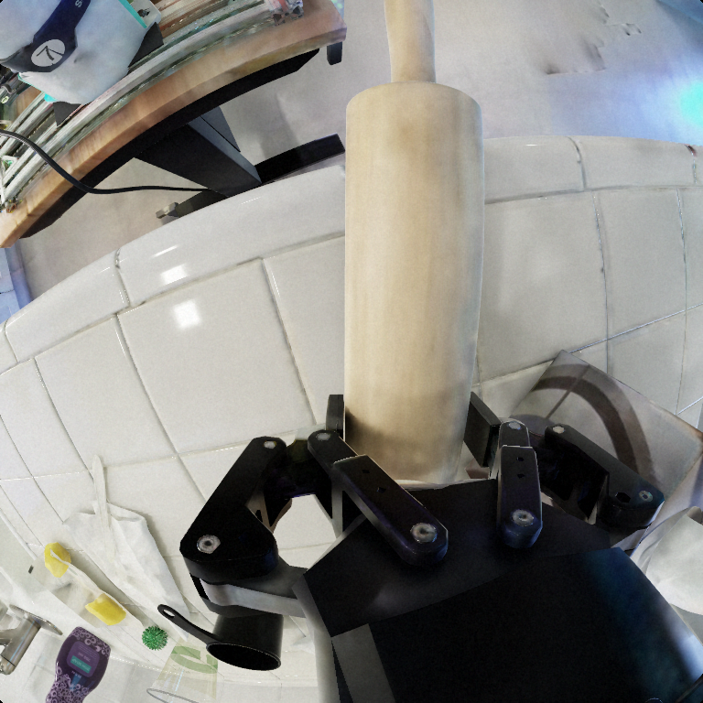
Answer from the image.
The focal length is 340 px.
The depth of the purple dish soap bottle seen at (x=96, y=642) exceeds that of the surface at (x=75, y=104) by 0.108 meters.
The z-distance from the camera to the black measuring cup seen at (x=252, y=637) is 0.230 meters.
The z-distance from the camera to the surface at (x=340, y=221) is 0.181 meters.
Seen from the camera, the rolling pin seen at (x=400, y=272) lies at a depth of 0.111 meters.
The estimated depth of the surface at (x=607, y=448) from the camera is 0.134 meters.
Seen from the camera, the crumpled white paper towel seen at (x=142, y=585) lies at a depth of 0.264 meters.
